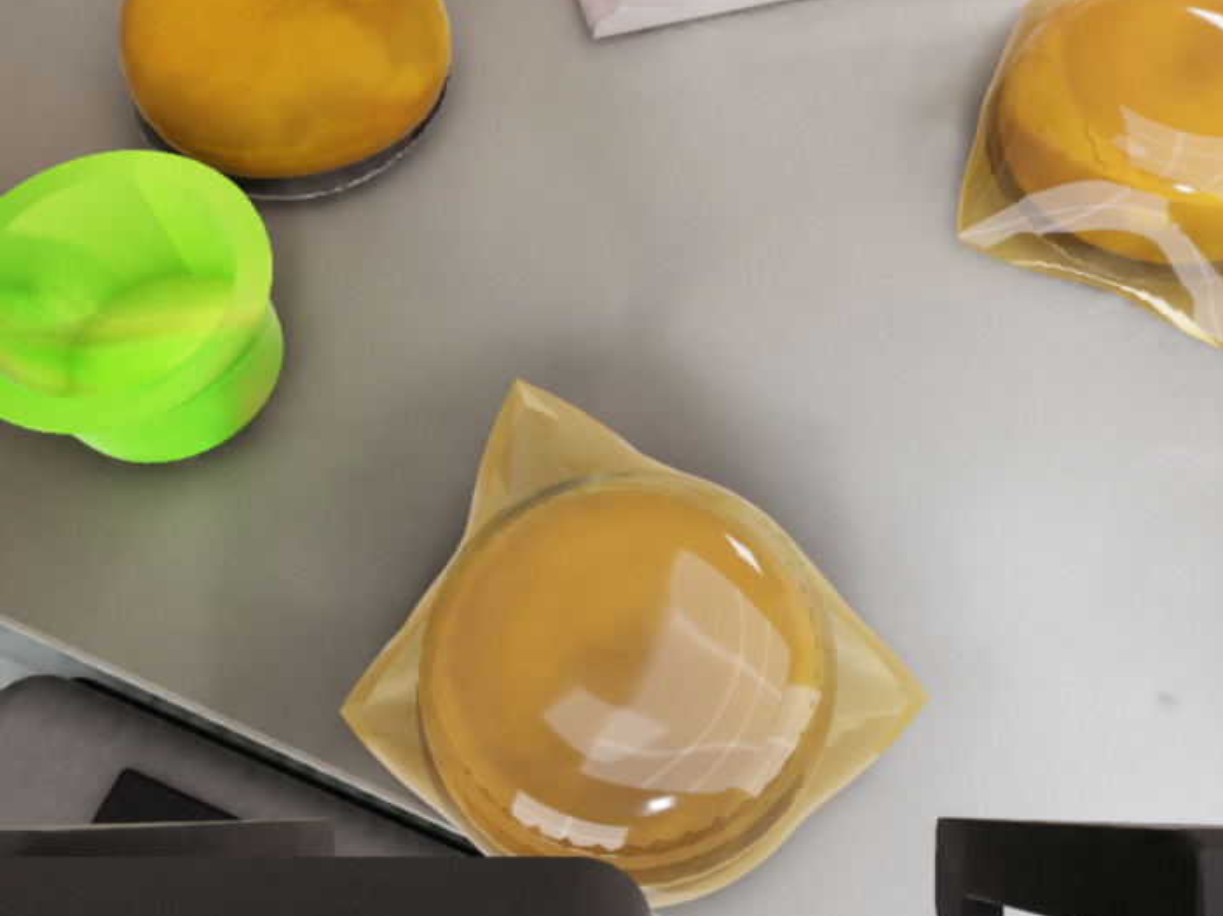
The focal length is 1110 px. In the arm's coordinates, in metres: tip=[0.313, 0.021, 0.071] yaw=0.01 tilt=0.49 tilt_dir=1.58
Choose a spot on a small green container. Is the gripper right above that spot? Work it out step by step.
Small green container: pixel (128, 346)
Where the gripper would land: (641, 877)
Offset right in the picture ≈ -0.129 m
Offset up in the picture ≈ 0.122 m
Picture right, in the arm's axes = (cos(yaw), sin(yaw)) = (cos(0.01), sin(0.01)) = (1.000, 0.010)
Picture up, in the arm's axes = (-sin(yaw), cos(yaw)) = (-0.010, 1.000)
Move = offset right × picture right + offset up × picture up = -0.129 × (1.000, 0.010) + 0.122 × (-0.010, 1.000) = (-0.130, 0.121) m
New position = tip + move = (0.313, 0.021) + (-0.130, 0.121) = (0.183, 0.142) m
Distance to move = √((-0.130)² + 0.121²) = 0.178 m
Lined up (within 0.02 m)? 0.178 ≥ 0.02, so no
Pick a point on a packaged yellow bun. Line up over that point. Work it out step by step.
Packaged yellow bun: pixel (609, 628)
Where the gripper would land: (641, 877)
Offset right in the picture ≈ -0.007 m
Offset up in the picture ≈ 0.043 m
Picture right, in the arm's axes = (cos(yaw), sin(yaw)) = (cos(0.01), sin(0.01)) = (1.000, 0.010)
Picture up, in the arm's axes = (-sin(yaw), cos(yaw)) = (-0.010, 1.000)
Move = offset right × picture right + offset up × picture up = -0.007 × (1.000, 0.010) + 0.043 × (-0.010, 1.000) = (-0.007, 0.043) m
New position = tip + move = (0.313, 0.021) + (-0.007, 0.043) = (0.306, 0.064) m
Distance to move = √((-0.007)² + 0.043²) = 0.044 m
Lined up before the move (within 0.02 m)? 0.044 ≥ 0.02, so no
